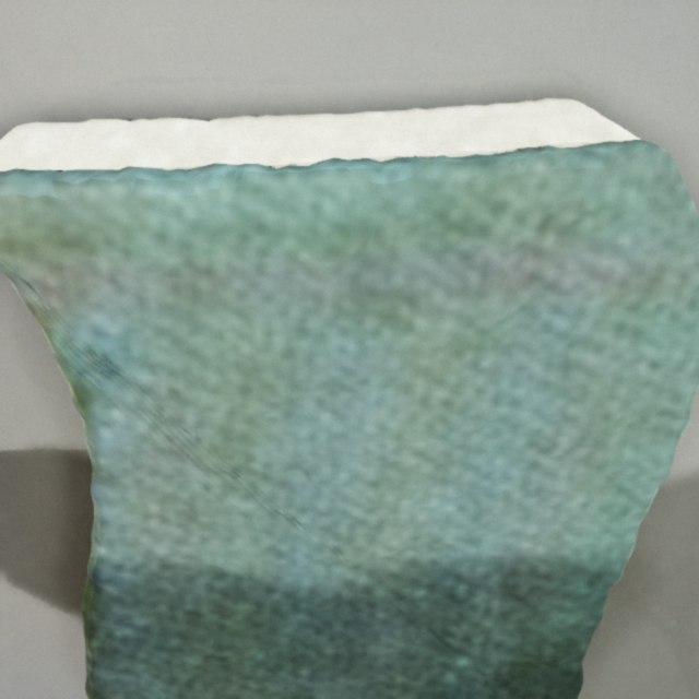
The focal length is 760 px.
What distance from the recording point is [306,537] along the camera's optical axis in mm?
97

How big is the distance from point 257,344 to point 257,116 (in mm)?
32

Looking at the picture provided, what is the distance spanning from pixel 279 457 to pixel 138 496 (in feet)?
0.06

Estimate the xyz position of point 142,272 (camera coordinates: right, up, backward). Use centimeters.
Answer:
(-2.1, 0.8, -7.8)

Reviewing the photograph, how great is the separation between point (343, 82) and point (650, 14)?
37mm

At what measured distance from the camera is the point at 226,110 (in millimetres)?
97

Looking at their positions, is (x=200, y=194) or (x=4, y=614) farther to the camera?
(x=4, y=614)

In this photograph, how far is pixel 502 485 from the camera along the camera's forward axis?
94 millimetres

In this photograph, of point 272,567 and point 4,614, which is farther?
point 4,614

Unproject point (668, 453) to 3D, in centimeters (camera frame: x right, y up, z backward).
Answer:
(3.8, -1.3, -9.2)

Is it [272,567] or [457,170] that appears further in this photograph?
[272,567]

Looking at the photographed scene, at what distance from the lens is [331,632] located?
106 mm

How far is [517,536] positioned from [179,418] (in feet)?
0.15

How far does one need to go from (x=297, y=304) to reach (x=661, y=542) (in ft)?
0.28

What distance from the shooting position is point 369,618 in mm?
105

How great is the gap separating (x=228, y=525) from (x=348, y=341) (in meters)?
0.03

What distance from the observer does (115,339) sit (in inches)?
3.21

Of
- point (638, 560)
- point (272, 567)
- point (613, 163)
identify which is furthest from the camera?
point (638, 560)

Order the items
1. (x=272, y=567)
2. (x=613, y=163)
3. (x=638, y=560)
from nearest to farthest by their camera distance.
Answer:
(x=613, y=163), (x=272, y=567), (x=638, y=560)

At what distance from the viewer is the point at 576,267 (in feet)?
0.26

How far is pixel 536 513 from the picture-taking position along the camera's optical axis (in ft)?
0.32

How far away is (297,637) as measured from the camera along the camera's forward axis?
0.353 feet

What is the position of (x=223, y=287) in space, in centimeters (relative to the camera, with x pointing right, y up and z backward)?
(-1.3, 0.6, -8.0)
